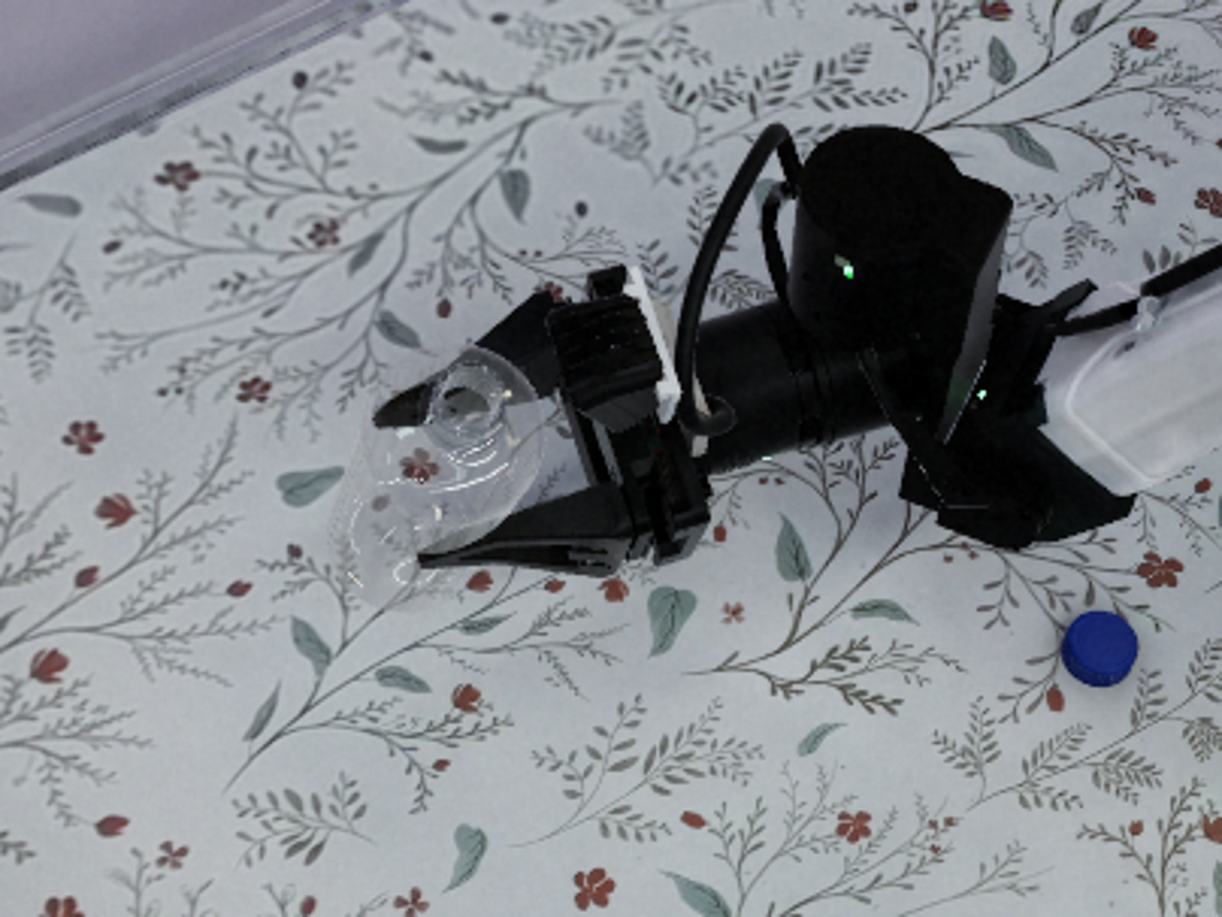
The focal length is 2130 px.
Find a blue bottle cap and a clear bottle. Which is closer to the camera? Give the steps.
Blue bottle cap: at (1093, 661), depth ≈ 86.0 cm
Clear bottle: at (394, 476), depth ≈ 72.0 cm
Comparison: 72.0 < 86.0
Answer: clear bottle
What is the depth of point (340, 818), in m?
0.82
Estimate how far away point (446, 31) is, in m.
1.04
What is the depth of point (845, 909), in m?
0.81
